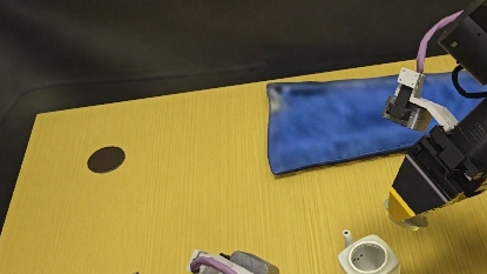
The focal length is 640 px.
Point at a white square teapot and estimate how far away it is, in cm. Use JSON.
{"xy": [371, 267], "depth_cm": 81.8}
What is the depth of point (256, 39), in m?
1.118
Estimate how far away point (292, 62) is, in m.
1.167
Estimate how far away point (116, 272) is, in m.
0.855
